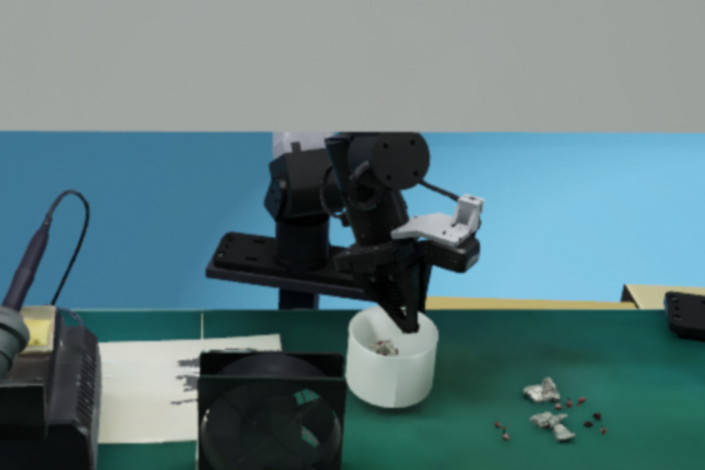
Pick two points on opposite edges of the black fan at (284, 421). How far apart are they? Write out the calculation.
Actual size ~ 12.4 cm
Endpoints: (196, 421), (344, 421)
Size in the image = 344 - 196 = 148 px
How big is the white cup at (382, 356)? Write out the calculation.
Actual size ~ 8.2 cm
Endpoints: (348, 352), (434, 363)
Size in the image = sqrt((434 - 348)**2 + (363 - 352)**2) = 87 px
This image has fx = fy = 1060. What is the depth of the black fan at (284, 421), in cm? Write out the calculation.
Distance = focal length * actual size / size in the image = 1060 * 12.4 / 148 = 88.8 cm
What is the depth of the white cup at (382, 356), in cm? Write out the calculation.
Distance = focal length * actual size / size in the image = 1060 * 8.2 / 87 = 99.9 cm
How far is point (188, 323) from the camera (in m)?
1.14
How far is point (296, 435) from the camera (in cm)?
89.4
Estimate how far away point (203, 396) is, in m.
0.87
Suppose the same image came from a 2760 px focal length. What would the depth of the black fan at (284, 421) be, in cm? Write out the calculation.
Distance = focal length * actual size / size in the image = 2760 * 12.4 / 148 = 231.2 cm
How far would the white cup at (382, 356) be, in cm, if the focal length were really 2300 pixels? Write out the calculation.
Distance = focal length * actual size / size in the image = 2300 * 8.2 / 87 = 216.8 cm
